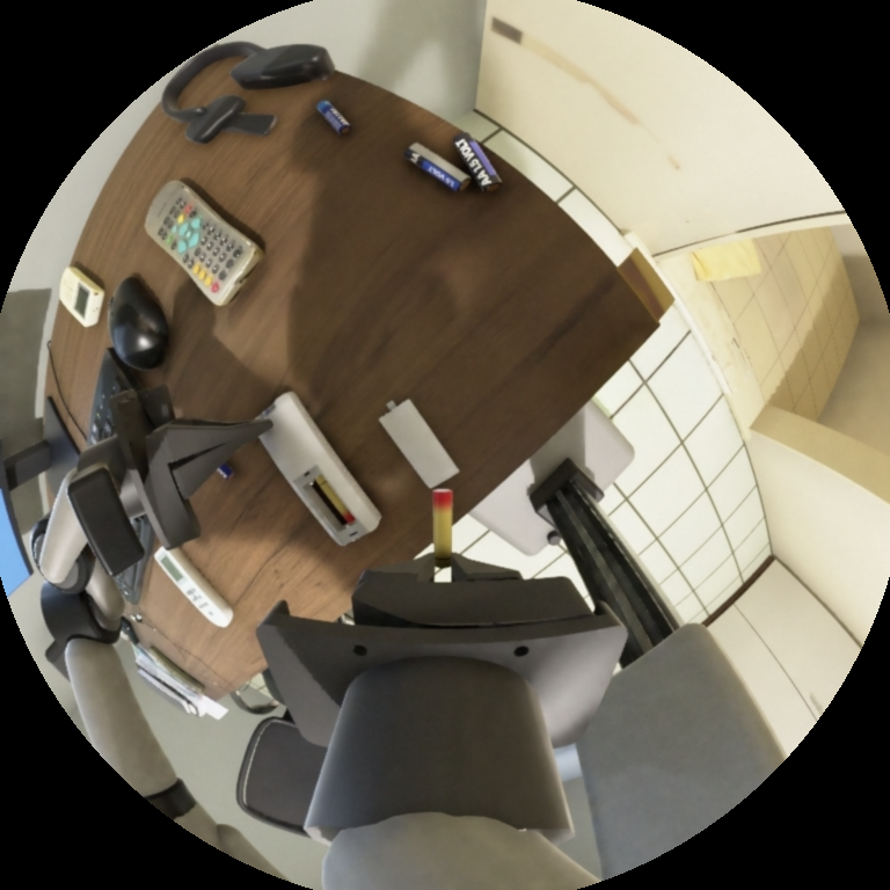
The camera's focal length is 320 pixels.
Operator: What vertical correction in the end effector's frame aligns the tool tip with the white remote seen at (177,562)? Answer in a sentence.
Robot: For the arm to point straight at the white remote seen at (177,562), its up/down shift in the gripper's own frame is 84 millimetres down.
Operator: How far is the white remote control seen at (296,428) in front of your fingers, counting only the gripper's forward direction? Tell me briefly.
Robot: Close to 49 millimetres.
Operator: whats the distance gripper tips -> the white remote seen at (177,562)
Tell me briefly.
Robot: Approximately 332 millimetres.
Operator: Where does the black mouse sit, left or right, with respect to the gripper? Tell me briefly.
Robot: Hmm, left.
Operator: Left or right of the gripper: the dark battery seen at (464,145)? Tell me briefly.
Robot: Hmm, right.
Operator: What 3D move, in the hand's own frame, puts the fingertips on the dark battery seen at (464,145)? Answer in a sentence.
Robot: You'd move 14 millimetres to the right, 266 millimetres up and 12 millimetres forward.
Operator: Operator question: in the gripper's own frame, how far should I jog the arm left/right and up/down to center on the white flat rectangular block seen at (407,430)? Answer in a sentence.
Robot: Aligning the claw with the white flat rectangular block seen at (407,430) in the gripper frame takes 25 millimetres to the left and 68 millimetres up.
